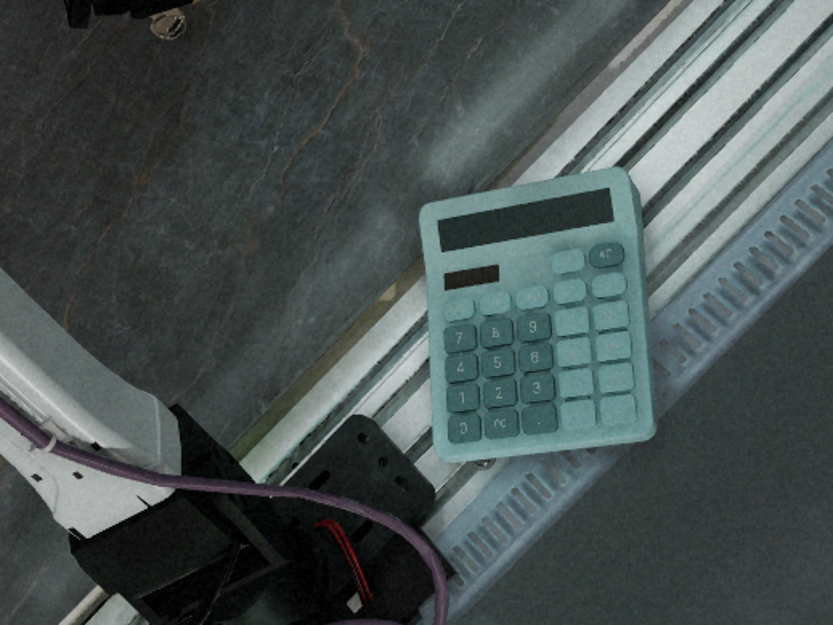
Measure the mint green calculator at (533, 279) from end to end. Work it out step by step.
True size ~ 14.6 cm
Opposite edges: (527, 183), (546, 451)
Size in pixels = sqrt((546 - 527)**2 + (451 - 183)**2) = 269 px
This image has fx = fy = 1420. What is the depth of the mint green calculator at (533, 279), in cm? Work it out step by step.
Distance from the camera = focal length * true size / size in pixels = 1420 * 14.6 / 269 = 77.1 cm
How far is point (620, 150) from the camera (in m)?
0.783
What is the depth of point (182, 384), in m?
0.865
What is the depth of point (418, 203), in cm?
82.8
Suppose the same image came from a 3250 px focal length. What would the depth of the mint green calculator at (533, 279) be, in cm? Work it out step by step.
Distance from the camera = focal length * true size / size in pixels = 3250 * 14.6 / 269 = 176.4 cm
